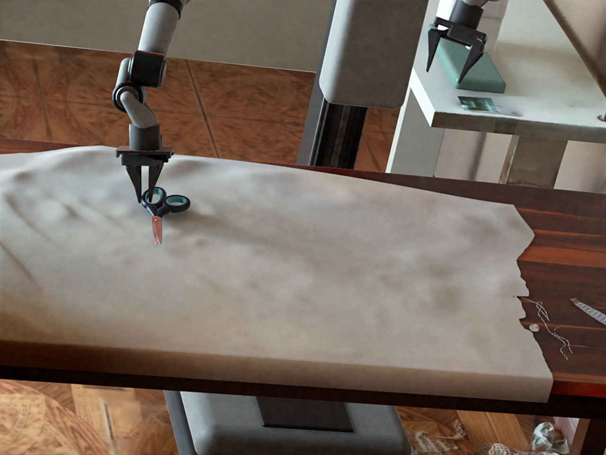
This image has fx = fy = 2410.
1. How far is the point at (58, 300) from the point at (372, 340)? Answer in centimetres.
approx 55 cm
2. The point at (9, 274) nearer to the lens than the point at (531, 210)? (Y/N)
Y
3. Compute the depth of the point at (600, 398) in camera coordinates. Answer in centimetres.
The camera is 435 cm from the point at (600, 398).
4. Check whether the point at (58, 300) lies at a greater depth than the point at (483, 23). (Y/N)
N
5. Give the 3D distance separating the point at (552, 304) and the point at (9, 274). Answer in centimetres.
Estimated: 102 cm.
6. Distance of the point at (372, 340) from the lens? Answer in centimetres.
421 cm or so.
7. Depth to the point at (552, 304), please. Answer in centimetres.
Estimated at 447 cm.
8. Between the point at (600, 398) and the point at (483, 23), what's the distance? Answer in centimetres.
Roughly 126 cm in a straight line.
